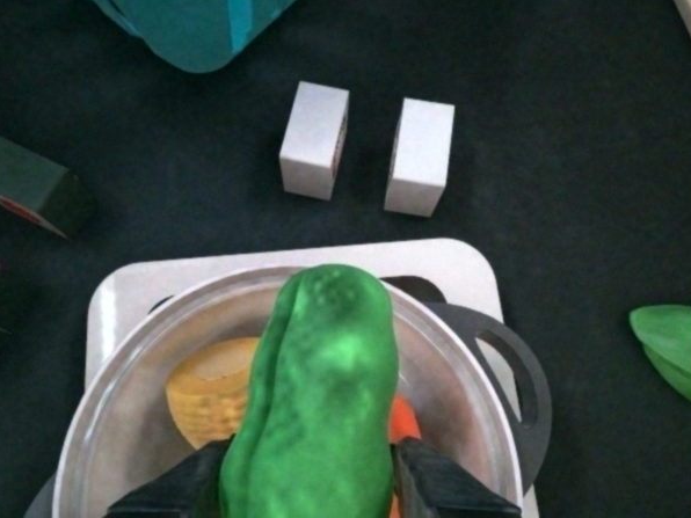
Operator: How close are the fingertips to the white block at x=307, y=123, distance-wise?
Robot: 0.150 m.
Operator: Where is the dark green block at x=28, y=187 relative to my fingertips, in my own frame?
Robot: 0.114 m left / 0.017 m up / 0.126 m forward.
Operator: Under 0.47 m from my fingertips to the husk leaf at x=674, y=376? (yes/no)
Robot: Yes.
